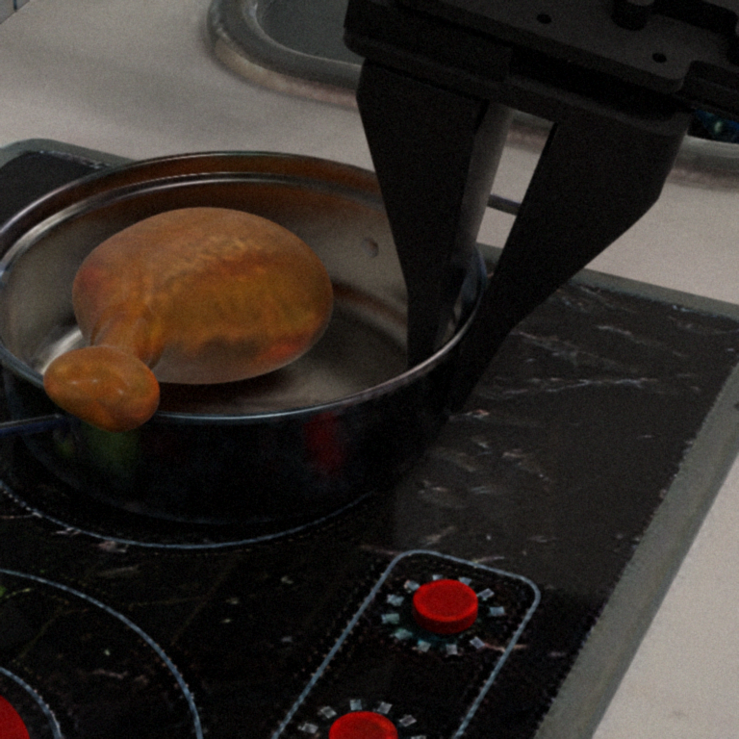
the depth at the drumstick @ (216, 313)?
444 mm

Estimate depth: the surface at (634, 664).
424 mm

What distance separates the surface at (486, 284) from the camera?
456 mm

